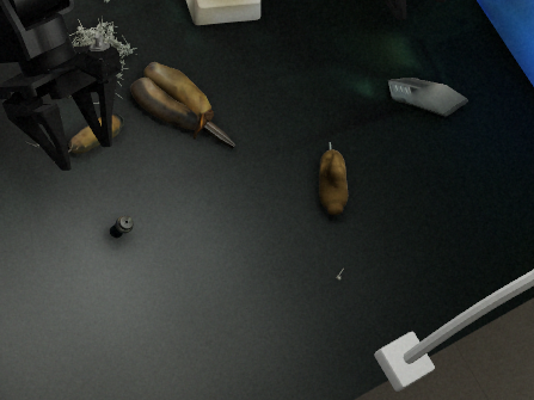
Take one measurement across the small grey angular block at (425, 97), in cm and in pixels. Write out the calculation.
Real size ≈ 3.3 cm
Endpoints: (422, 108), (430, 82)
Size in the image = √((430 - 422)² + (108 - 82)²) = 27 px
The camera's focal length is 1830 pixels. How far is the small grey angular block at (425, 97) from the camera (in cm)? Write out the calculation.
Depth = focal length · real size / size in the image = 1830 · 3.3 / 27 = 223.7 cm
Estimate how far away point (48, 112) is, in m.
1.77
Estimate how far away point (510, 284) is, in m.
1.80
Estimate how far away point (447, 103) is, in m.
2.16
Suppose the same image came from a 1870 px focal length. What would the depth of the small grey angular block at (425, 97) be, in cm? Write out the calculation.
Depth = focal length · real size / size in the image = 1870 · 3.3 / 27 = 228.6 cm
